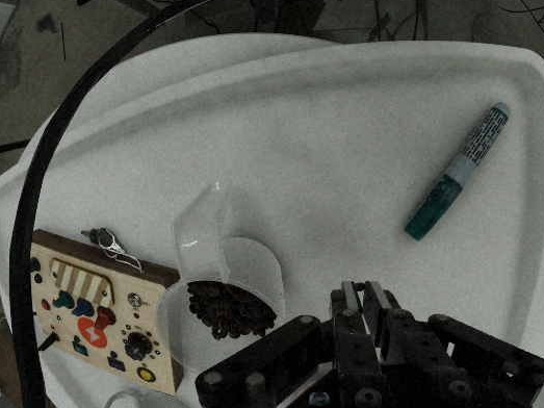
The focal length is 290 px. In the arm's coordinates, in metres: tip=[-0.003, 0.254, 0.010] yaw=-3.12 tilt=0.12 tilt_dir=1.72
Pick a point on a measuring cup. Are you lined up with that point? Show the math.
Measuring cup: at (252, 273)
Going straight down, the gripper lands at: (344, 246)
Gap right in the picture ≈ -0.064 m
Gap up in the picture ≈ 0.008 m (measured parallel to the ground, though from here the point appears below the landing spot)
Picture right, in the arm's axes = (cos(yaw), sin(yaw)) = (cos(-3.12), sin(-3.12)) = (-1.000, -0.022)
Picture up, in the arm's axes = (-sin(yaw), cos(yaw)) = (0.022, -1.000)
Move = gap right × picture right + gap up × picture up = -0.064 × (-1.000, -0.022) + 0.008 × (0.022, -1.000) = (0.064, -0.007) m
Target = tip + move = (-0.003, 0.254) + (0.064, -0.007) = (0.061, 0.247) m
Length of the move = √(0.064² + (-0.007)²) = 0.064 m
Lined up (within 0.02 m)? 0.064 ≥ 0.02, so no
